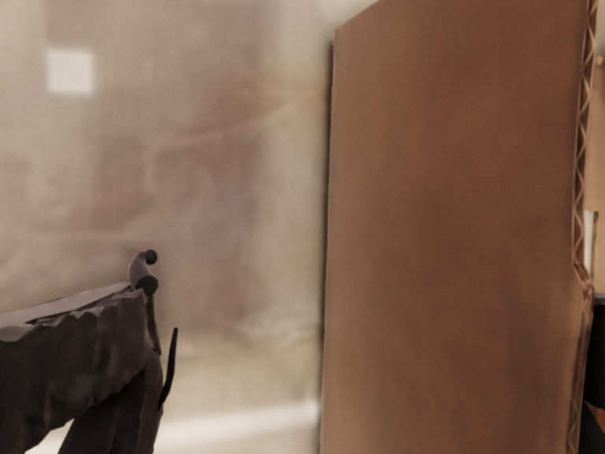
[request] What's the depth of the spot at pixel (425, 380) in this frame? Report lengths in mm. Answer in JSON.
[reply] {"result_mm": 67}
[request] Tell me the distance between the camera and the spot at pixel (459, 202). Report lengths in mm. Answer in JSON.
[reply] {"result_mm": 61}
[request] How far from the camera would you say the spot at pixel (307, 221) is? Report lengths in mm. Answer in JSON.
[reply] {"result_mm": 104}
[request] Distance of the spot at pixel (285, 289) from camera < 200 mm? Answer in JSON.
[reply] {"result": true}
